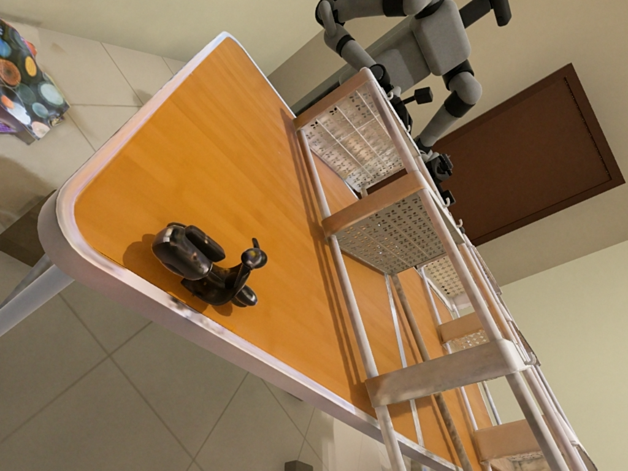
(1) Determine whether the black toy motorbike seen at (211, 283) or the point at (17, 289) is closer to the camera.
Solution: The black toy motorbike seen at (211, 283)
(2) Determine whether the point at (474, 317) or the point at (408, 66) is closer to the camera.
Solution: The point at (474, 317)
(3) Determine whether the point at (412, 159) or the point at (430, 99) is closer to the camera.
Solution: The point at (412, 159)
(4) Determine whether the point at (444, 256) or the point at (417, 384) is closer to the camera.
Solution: The point at (417, 384)
